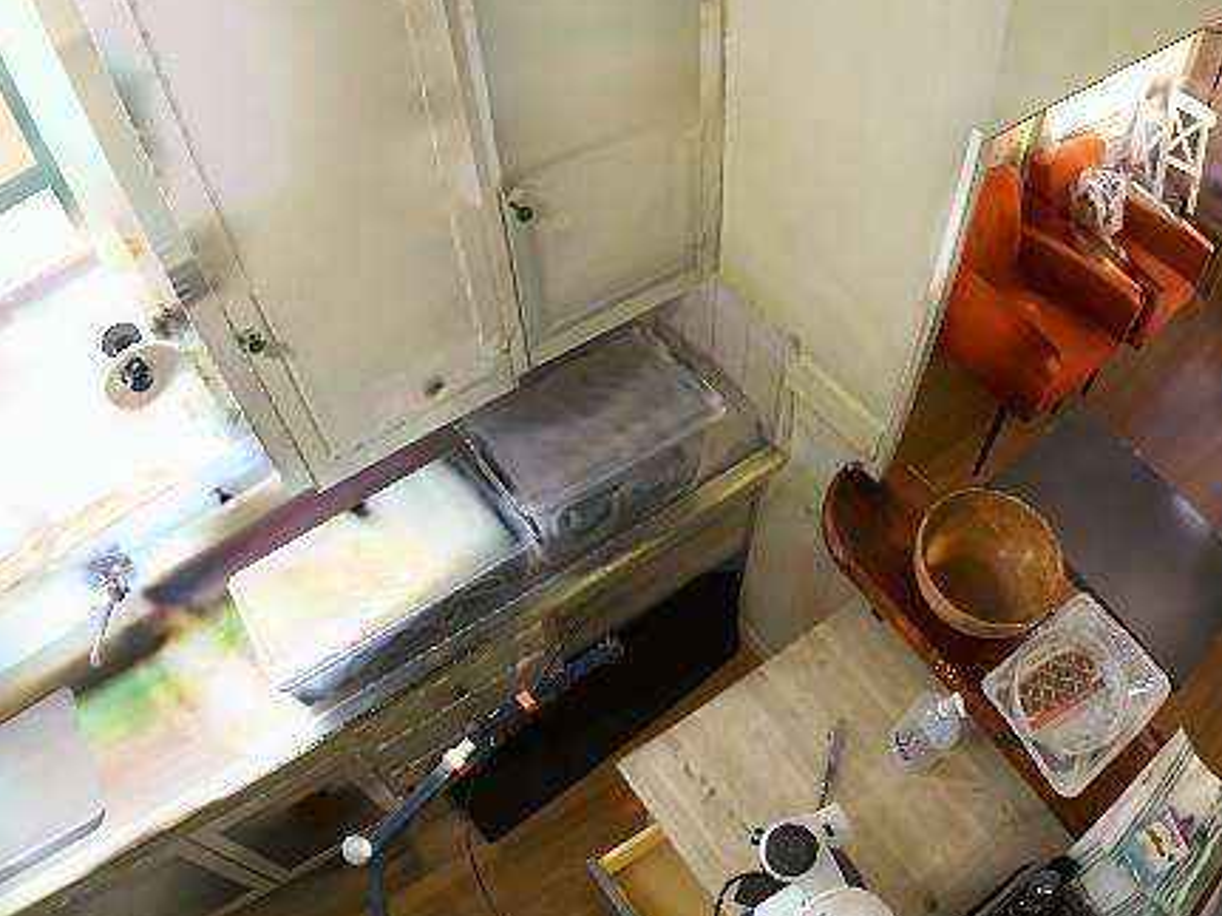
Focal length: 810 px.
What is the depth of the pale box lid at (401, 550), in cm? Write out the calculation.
Real span ~ 56.6 cm
Opposite edges: (252, 638), (501, 493)
Span in the image = sqrt((501 - 252)**2 + (638 - 493)**2) = 288 px
Depth = focal length * real span / span in the image = 810 * 56.6 / 288 = 159.2 cm
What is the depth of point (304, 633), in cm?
146.6
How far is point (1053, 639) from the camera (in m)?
1.199
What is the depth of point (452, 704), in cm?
174.8
